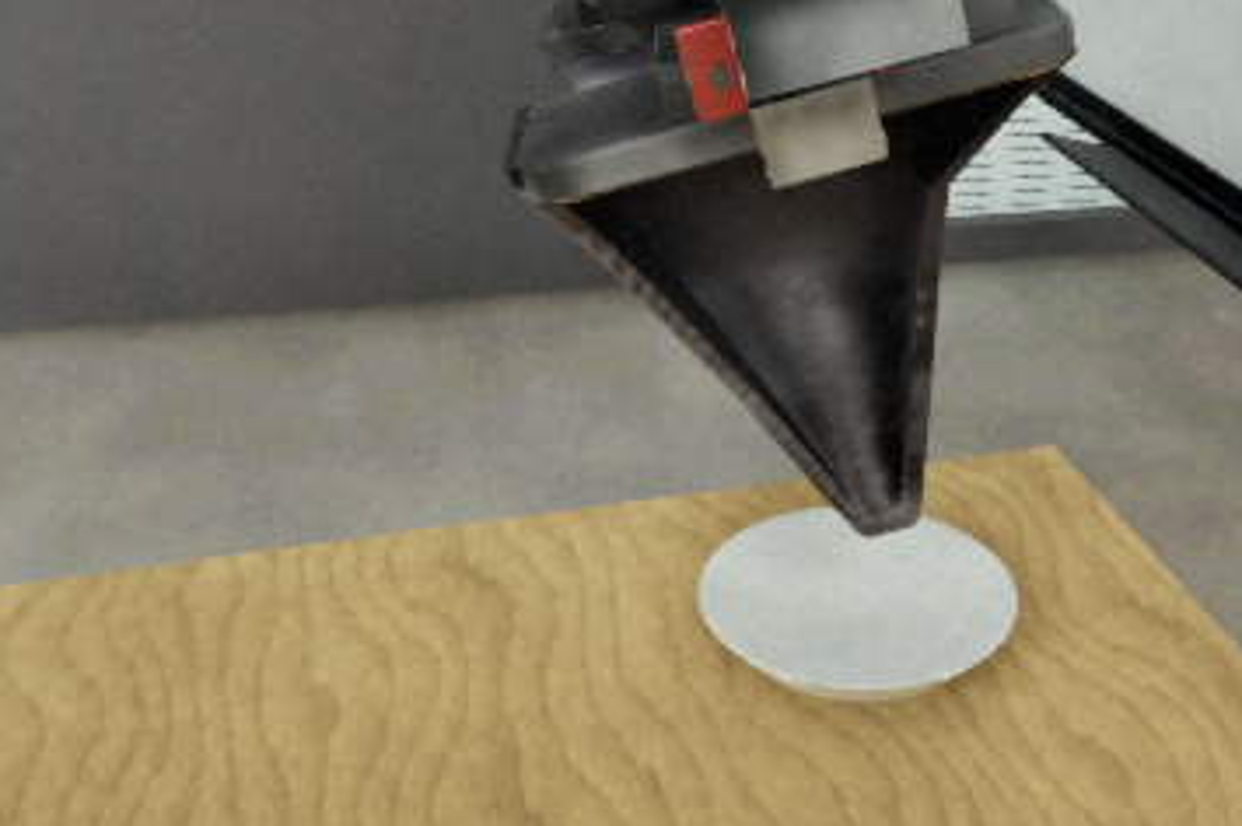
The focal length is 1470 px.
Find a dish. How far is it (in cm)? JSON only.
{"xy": [939, 621], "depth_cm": 23.5}
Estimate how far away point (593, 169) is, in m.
0.155
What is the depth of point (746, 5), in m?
0.109
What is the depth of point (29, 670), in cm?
22.8
